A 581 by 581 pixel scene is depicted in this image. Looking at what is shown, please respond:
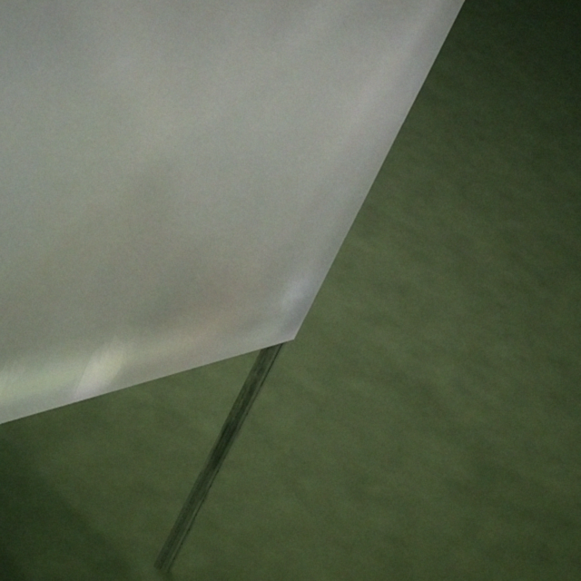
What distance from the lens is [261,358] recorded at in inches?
151.15

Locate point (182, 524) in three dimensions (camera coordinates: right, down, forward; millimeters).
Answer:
(-227, 489, 4060)

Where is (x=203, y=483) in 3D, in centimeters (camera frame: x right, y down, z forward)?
(-17.8, 39.6, 399.0)

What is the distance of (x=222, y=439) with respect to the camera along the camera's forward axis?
3.948 meters

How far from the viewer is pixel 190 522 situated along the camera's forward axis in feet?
13.253

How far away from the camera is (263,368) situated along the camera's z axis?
3839mm

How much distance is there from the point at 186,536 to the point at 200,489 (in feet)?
0.406

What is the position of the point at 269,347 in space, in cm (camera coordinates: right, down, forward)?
(-4.2, 11.2, 383.2)

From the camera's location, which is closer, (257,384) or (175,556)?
(257,384)

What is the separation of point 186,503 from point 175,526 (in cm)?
6.6

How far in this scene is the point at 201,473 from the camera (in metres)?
3.988

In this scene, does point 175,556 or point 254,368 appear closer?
point 254,368

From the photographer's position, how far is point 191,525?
4.063 metres

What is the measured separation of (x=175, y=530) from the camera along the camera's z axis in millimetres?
4062

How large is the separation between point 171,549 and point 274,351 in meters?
0.545

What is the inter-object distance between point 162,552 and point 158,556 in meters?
0.016

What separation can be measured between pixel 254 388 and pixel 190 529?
0.390m

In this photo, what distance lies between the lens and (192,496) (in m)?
4.016

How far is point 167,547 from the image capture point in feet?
13.408

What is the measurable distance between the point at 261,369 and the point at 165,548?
1.653ft
